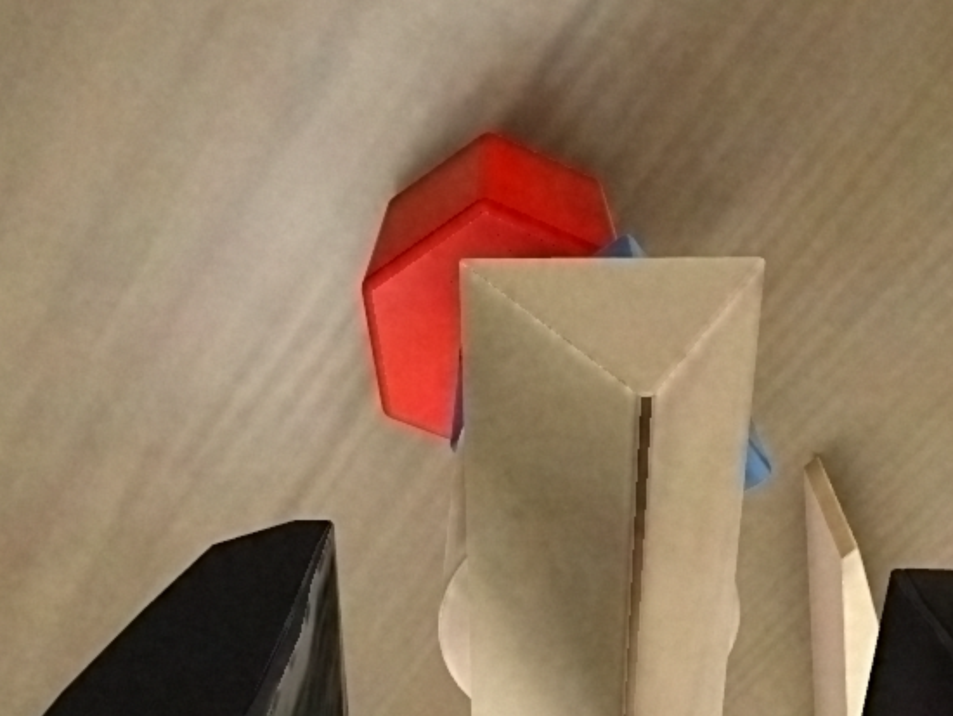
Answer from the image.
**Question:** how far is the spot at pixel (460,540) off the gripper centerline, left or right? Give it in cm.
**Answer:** left: 1.5 cm

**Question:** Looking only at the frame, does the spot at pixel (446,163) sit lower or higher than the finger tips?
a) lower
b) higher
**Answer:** b

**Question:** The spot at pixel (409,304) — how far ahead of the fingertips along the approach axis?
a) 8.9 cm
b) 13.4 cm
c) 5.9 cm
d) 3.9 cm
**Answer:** c

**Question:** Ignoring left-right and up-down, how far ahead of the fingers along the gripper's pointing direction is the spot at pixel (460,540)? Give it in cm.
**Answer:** 0.6 cm

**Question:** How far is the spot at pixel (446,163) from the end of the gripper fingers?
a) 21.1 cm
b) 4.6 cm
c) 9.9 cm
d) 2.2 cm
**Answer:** c

